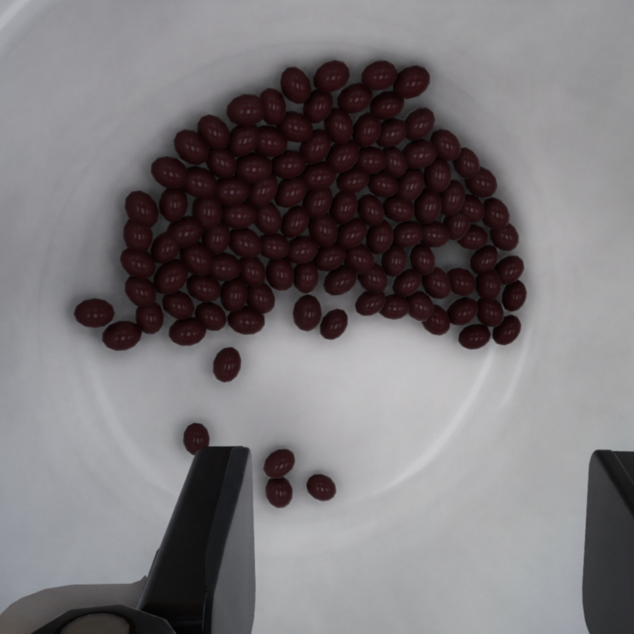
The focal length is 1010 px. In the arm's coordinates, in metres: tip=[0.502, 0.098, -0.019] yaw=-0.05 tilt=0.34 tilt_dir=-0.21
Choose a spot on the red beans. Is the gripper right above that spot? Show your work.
Red beans: at (381, 105)
Spot straight below the gripper: (259, 331)
Gap right in the picture ≈ 0.023 m
Gap up in the picture ≈ 0.042 m
Picture right, in the arm's axes = (cos(yaw), sin(yaw)) = (cos(-0.05), sin(-0.05)) = (0.999, -0.050)
Picture up, in the arm's axes = (-sin(yaw), cos(yaw)) = (0.050, 0.999)
Move = gap right * picture right + gap up * picture up = 0.023 * (0.999, -0.050) + 0.042 * (0.050, 0.999) = (0.025, 0.041) m
Target = tip + move = (0.502, 0.098) + (0.025, 0.041) = (0.527, 0.139) m
Length of the move = sqrt(0.025^2 + 0.041^2) = 0.048 m
Lined up (within 0.02 m)? 0.048 >= 0.02, so no
